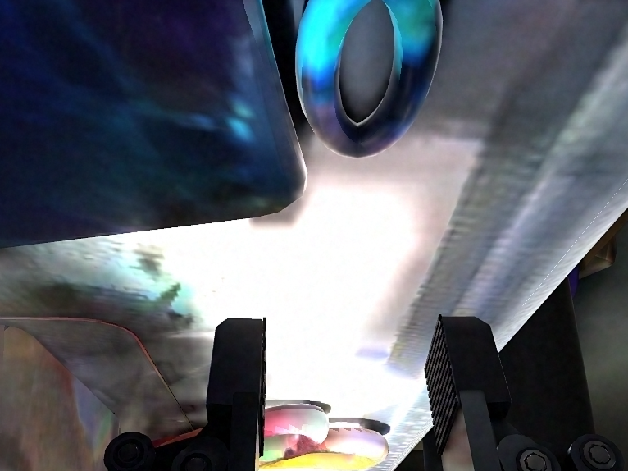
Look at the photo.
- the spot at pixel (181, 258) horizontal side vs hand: left
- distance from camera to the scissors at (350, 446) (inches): 11.8
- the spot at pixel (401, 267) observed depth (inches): 6.4
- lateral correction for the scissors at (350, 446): right
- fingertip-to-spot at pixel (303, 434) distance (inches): 6.3
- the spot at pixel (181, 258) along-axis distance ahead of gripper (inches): 1.3
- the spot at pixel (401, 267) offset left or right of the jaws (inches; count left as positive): -0.6
